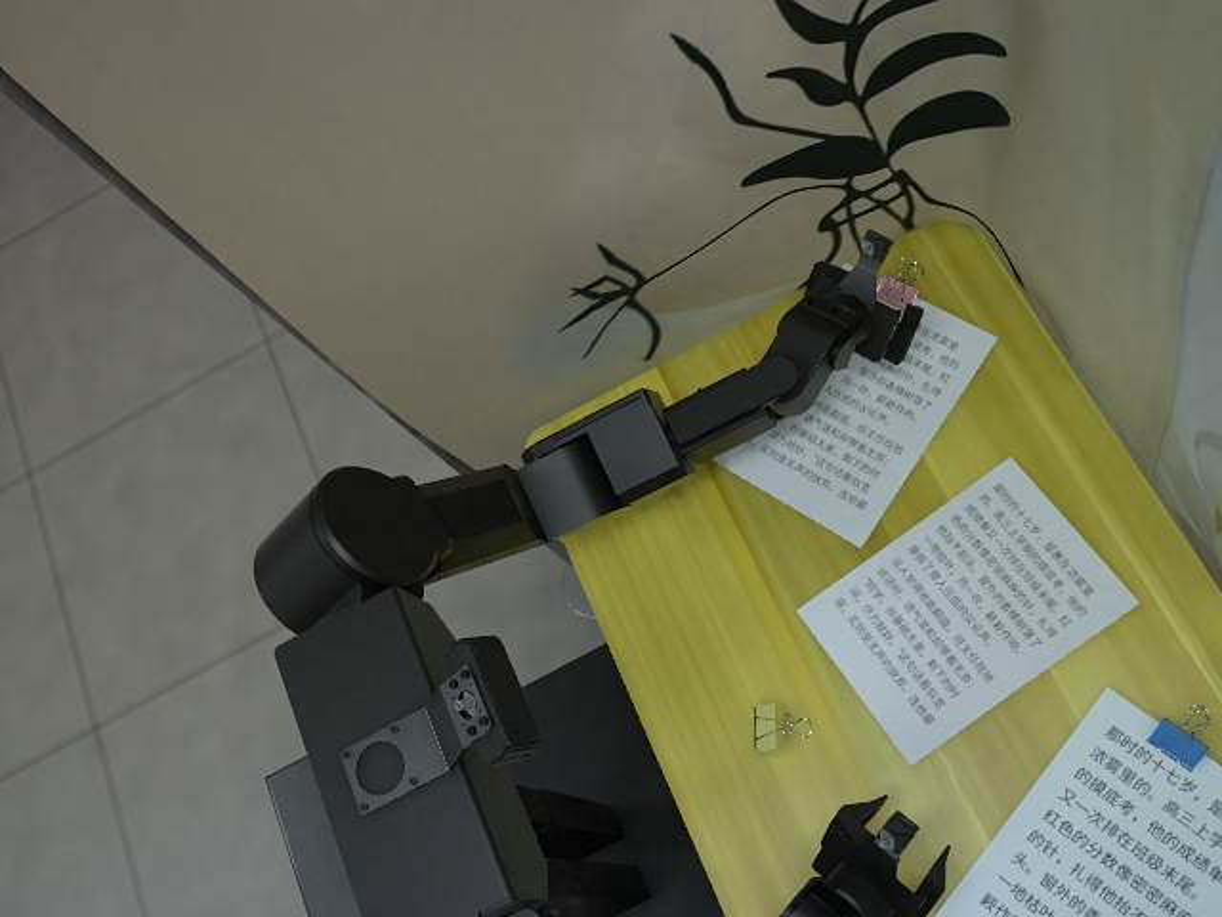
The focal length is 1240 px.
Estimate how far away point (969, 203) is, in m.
1.418
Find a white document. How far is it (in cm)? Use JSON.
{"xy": [946, 639], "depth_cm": 134.9}
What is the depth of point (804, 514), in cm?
143.6
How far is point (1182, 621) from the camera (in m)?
1.294
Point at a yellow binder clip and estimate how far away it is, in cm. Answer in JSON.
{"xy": [766, 736], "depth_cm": 135.8}
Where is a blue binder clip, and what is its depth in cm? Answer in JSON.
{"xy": [1188, 755], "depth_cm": 124.3}
